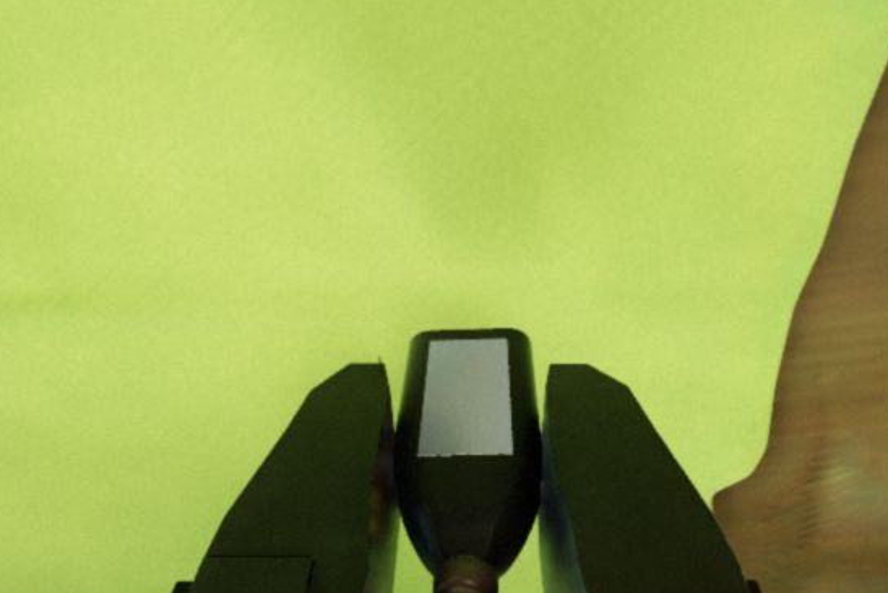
Measured across, the black bottle at (444, 462) comes to 21 mm.
